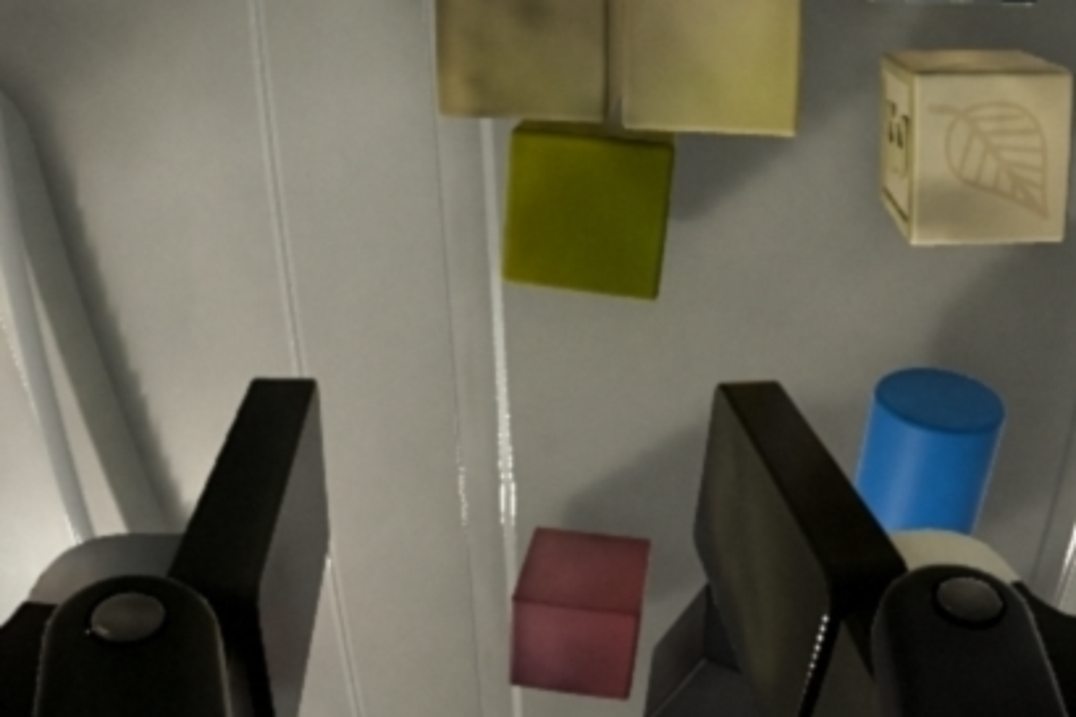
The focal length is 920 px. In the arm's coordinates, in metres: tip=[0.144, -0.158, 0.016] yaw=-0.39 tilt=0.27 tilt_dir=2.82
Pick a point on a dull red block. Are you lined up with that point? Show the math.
Dull red block: at (599, 631)
Going straight down, the gripper lands at: (590, 260)
Offset right in the image ≈ 0.008 m
Offset up in the image ≈ -0.087 m
Image right, in the arm's axes = (cos(yaw), sin(yaw)) = (cos(-0.39), sin(-0.39)) = (0.925, -0.380)
Image up, in the arm's axes = (-sin(yaw), cos(yaw)) = (0.380, 0.925)
Move = offset right × image right + offset up × image up = 0.008 × (0.925, -0.380) + (-0.087) × (0.380, 0.925) = (-0.026, -0.084) m
New position = tip + move = (0.144, -0.158) + (-0.026, -0.084) = (0.118, -0.242) m
Distance to move = √((-0.026)² + (-0.084)²) = 0.088 m
Lined up (within 0.02 m)? 0.088 ≥ 0.02, so no
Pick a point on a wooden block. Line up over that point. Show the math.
Wooden block: at (499, 3)
Going straight down, the gripper lands at: (590, 260)
Offset right in the image ≈ -0.017 m
Offset up in the image ≈ 0.044 m
Image right, in the arm's axes = (cos(yaw), sin(yaw)) = (cos(-0.39), sin(-0.39)) = (0.925, -0.380)
Image up, in the arm's axes = (-sin(yaw), cos(yaw)) = (0.380, 0.925)
Move = offset right × image right + offset up × image up = -0.017 × (0.925, -0.380) + 0.044 × (0.380, 0.925) = (0.001, 0.047) m
New position = tip + move = (0.144, -0.158) + (0.001, 0.047) = (0.145, -0.111) m
Distance to move = √(0.001² + 0.047²) = 0.047 m
Already lined up (within 0.02 m)? 0.047 ≥ 0.02, so no
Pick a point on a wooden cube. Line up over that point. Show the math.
Wooden cube: at (681, 27)
Going straight down, the gripper lands at: (590, 260)
Offset right in the image ≈ 0.013 m
Offset up in the image ≈ 0.041 m
Image right, in the arm's axes = (cos(yaw), sin(yaw)) = (cos(-0.39), sin(-0.39)) = (0.925, -0.380)
Image up, in the arm's axes = (-sin(yaw), cos(yaw)) = (0.380, 0.925)
Move = offset right × image right + offset up × image up = 0.013 × (0.925, -0.380) + 0.041 × (0.380, 0.925) = (0.028, 0.033) m
New position = tip + move = (0.144, -0.158) + (0.028, 0.033) = (0.172, -0.125) m
Distance to move = √(0.028² + 0.033²) = 0.043 m
Already lined up (within 0.02 m)? 0.043 ≥ 0.02, so no
